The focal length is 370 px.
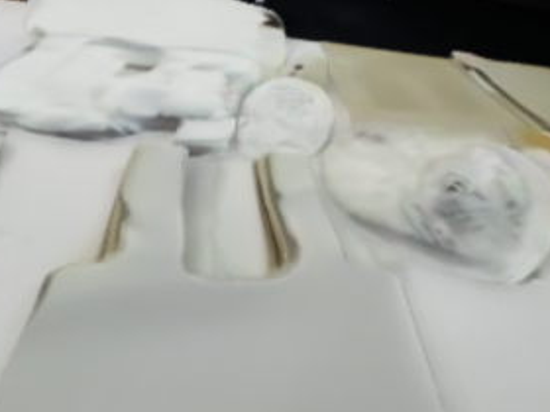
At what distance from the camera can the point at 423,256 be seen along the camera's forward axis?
607mm

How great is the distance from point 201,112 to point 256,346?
0.452 meters

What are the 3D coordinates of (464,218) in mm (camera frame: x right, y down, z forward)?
(315, 18, 571)

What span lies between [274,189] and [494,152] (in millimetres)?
439

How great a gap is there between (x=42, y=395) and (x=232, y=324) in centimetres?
18.4

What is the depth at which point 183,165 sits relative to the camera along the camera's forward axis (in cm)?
63.0

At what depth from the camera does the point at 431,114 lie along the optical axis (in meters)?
0.908

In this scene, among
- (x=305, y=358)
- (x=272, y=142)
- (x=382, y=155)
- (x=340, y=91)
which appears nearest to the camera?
(x=305, y=358)

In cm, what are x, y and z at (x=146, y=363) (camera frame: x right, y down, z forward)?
(-12.7, 16.0, 42.4)

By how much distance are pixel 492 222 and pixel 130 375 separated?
543 millimetres

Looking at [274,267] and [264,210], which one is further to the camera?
[264,210]

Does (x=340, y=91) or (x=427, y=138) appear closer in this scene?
(x=427, y=138)

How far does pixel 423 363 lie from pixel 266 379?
192mm

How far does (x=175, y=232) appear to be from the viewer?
0.536 metres

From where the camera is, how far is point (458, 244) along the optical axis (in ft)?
1.887

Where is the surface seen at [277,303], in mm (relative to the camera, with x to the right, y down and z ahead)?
(10, 118, 485)

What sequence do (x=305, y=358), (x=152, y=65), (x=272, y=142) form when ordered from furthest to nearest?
(x=152, y=65)
(x=272, y=142)
(x=305, y=358)

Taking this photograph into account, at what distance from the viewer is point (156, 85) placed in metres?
0.741

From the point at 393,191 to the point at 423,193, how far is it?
0.051 metres

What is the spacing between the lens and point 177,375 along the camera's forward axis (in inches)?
16.54

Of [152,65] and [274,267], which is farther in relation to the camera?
[152,65]

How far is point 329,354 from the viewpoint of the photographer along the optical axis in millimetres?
450

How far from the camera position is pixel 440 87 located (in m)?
1.035
